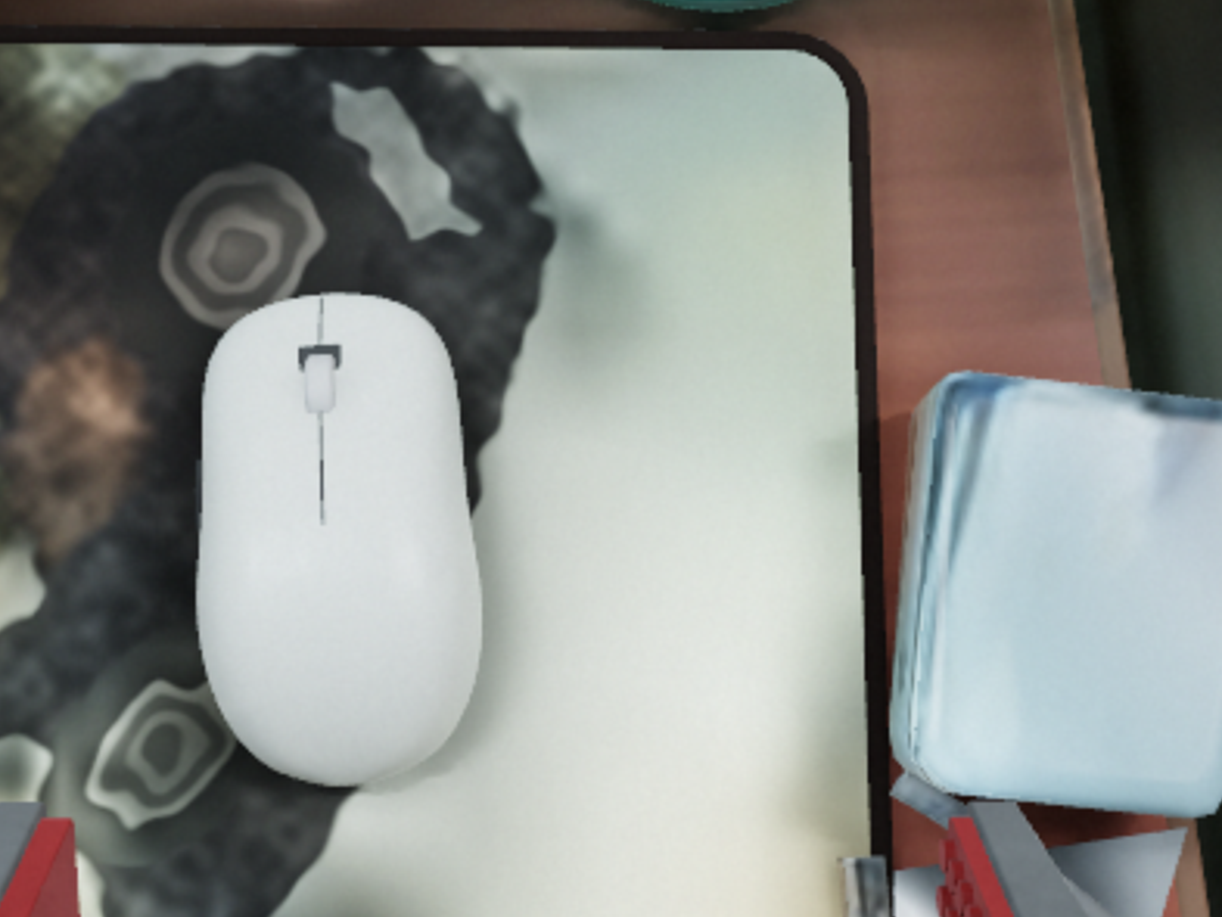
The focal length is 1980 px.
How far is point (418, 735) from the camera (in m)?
0.40
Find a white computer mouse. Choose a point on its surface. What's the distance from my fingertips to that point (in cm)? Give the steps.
Where the fingertips would meet: pixel (508, 839), depth ≈ 20.9 cm
White computer mouse: pixel (318, 517), depth ≈ 39.3 cm
Ahead = object depth - fingertip depth = 39.3 - 20.9 = 18.4 cm
Right of the fingertips ≈ -4.0 cm
Down from the fingertips ≈ -1.7 cm
Total distance = √(ahead² + right² + down²) = √(18.4² + (-4.0)² + (-1.7)²) = 18.9 cm
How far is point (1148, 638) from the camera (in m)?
0.38
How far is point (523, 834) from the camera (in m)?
0.41
